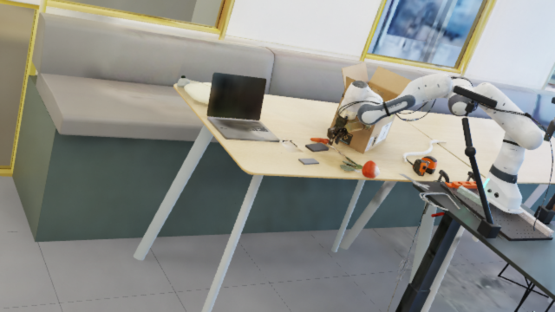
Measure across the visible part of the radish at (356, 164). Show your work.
Physical span ≈ 17.5 cm
Edges: (343, 160), (379, 172)
Span in pixels = sqrt((379 - 343)^2 + (172 - 160)^2) = 38 px
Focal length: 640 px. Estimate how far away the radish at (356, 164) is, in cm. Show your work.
Distance from the camera = focal length * physical span / span in pixels = 640 * 17.5 / 38 = 294.7 cm
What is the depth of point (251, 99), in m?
3.013
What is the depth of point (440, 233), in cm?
310.6
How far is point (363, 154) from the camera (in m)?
3.127
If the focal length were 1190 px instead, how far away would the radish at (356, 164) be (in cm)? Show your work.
Distance from the camera = focal length * physical span / span in pixels = 1190 * 17.5 / 38 = 548.0 cm
